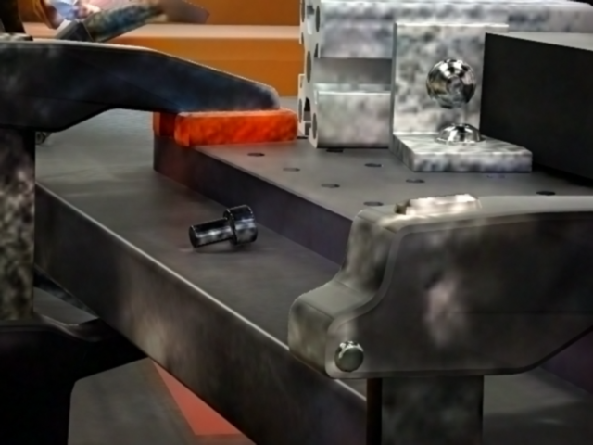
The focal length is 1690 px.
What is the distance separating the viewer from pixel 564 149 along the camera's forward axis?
0.46m

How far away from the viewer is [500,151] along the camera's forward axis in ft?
1.55

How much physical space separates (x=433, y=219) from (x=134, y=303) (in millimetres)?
187

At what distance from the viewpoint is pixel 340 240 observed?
413 mm

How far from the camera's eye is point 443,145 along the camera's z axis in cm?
48.0

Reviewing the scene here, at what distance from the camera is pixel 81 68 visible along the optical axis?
49.0cm

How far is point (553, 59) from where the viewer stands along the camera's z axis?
46.4cm

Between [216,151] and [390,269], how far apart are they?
0.824ft

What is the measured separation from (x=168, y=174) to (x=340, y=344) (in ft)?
0.93

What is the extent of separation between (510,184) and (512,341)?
0.20 metres

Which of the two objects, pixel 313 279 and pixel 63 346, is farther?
pixel 63 346

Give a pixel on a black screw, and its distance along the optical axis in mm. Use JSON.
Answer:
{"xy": [230, 226], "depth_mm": 425}

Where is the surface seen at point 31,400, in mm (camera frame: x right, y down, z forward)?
(-78, 52, 499)

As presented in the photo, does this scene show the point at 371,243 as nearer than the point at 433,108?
Yes

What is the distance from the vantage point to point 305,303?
0.832ft

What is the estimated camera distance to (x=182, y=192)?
501 mm

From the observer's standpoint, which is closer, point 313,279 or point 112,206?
point 313,279

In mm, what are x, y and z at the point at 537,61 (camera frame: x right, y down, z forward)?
(67, -45, 471)
